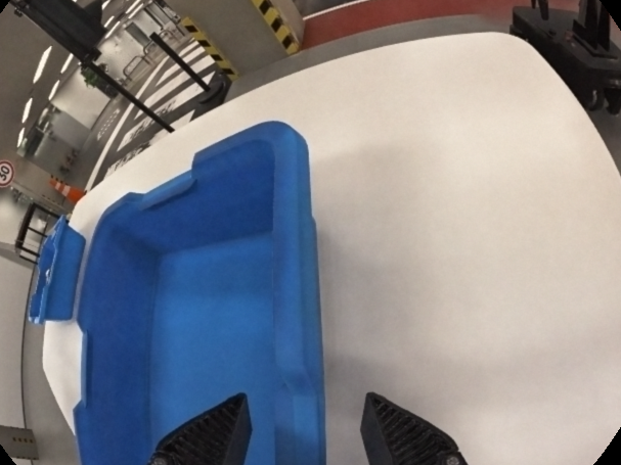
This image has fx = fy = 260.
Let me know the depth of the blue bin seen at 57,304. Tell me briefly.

About 12.4 inches.

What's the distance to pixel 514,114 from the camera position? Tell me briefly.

Its depth is about 5.6 inches.

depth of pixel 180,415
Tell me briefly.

Roughly 6.4 inches.

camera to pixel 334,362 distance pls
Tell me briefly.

That's 5.5 inches.

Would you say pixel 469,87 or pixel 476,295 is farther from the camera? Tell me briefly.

My answer is pixel 469,87.

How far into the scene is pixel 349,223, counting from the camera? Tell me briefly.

Around 6.7 inches.

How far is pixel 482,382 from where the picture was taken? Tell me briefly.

Somewhere near 3.9 inches.

